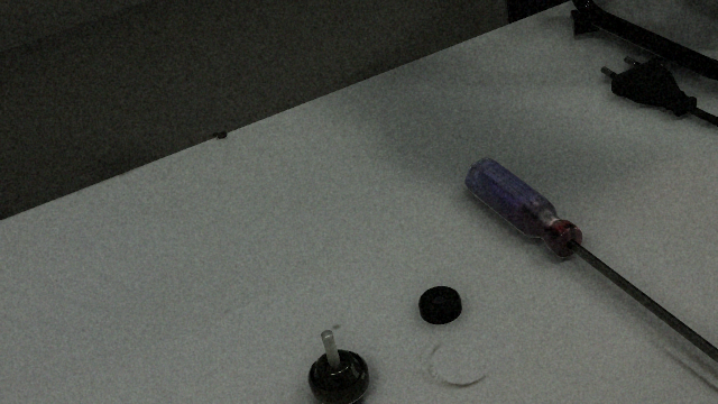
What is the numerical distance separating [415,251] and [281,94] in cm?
181.0

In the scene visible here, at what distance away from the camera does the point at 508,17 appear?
50.95 inches

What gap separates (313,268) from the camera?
532 millimetres

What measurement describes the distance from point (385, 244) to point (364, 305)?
4.6 centimetres

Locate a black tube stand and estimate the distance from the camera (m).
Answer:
[672, 51], 0.603 m

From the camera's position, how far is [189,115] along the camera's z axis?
230.8 centimetres

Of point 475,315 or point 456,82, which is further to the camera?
point 456,82

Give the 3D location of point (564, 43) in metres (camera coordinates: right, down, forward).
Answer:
(0.134, -0.103, 0.667)

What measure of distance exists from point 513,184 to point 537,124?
8.7 centimetres

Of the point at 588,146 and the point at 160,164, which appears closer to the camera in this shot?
the point at 588,146

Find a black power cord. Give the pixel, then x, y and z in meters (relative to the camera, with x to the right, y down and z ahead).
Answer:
(653, 76), at (0.171, -0.072, 0.595)

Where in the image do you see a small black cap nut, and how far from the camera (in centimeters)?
[434, 306], 48.2 centimeters

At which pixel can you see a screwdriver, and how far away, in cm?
(518,199), 51.5 cm

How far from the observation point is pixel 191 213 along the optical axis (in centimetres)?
59.0

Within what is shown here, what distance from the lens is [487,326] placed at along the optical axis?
1.564ft

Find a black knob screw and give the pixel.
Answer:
(350,383)

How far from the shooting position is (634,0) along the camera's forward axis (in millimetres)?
695

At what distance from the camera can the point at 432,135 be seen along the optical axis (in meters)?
0.610

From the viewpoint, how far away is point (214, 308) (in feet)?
1.711

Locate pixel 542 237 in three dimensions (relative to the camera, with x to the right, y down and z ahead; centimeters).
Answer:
(9.0, 1.7, 50.6)

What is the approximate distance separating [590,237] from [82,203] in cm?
30.2

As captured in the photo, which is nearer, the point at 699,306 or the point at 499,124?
the point at 699,306
